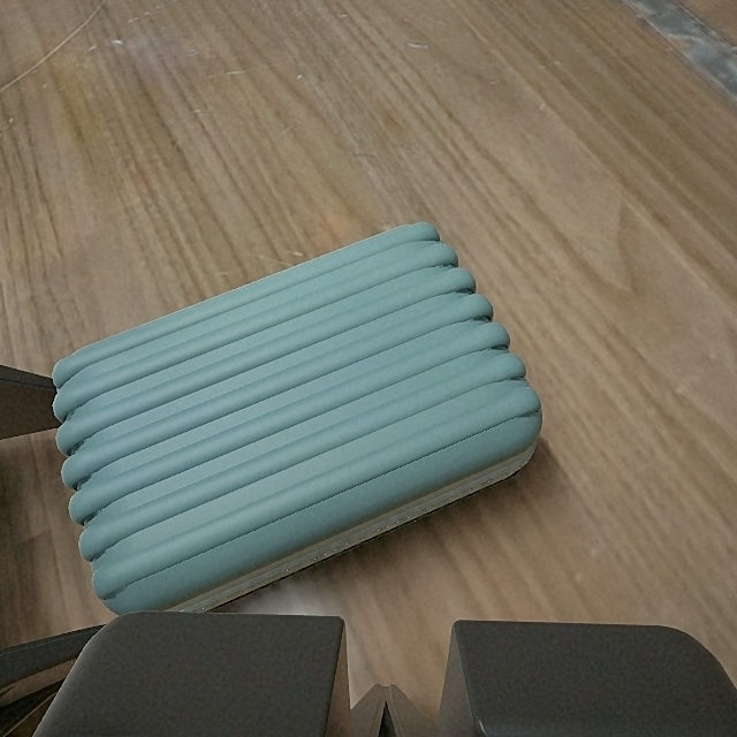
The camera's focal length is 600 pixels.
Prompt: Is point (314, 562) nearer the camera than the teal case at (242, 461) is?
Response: no

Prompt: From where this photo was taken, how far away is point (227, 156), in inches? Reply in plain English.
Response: Around 10 inches.

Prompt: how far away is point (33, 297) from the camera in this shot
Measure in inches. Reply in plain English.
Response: Looks like 9 inches.

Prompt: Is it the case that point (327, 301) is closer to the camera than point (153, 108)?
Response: yes

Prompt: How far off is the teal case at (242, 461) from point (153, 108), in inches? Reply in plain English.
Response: That's roughly 8 inches.

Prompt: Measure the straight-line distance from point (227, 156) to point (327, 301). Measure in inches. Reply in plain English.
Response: Looks like 5 inches.

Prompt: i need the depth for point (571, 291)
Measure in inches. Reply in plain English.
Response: Roughly 8 inches.

